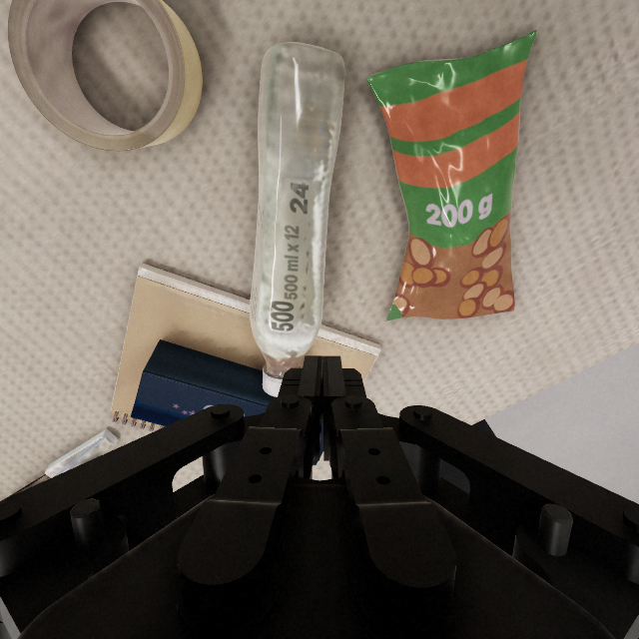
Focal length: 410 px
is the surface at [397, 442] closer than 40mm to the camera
No

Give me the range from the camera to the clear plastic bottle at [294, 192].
257mm

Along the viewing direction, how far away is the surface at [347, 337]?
354mm

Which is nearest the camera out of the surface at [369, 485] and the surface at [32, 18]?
The surface at [369, 485]

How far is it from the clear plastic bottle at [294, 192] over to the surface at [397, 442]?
202mm

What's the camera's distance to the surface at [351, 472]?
78mm

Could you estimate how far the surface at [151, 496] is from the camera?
90mm

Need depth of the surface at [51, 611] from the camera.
58mm

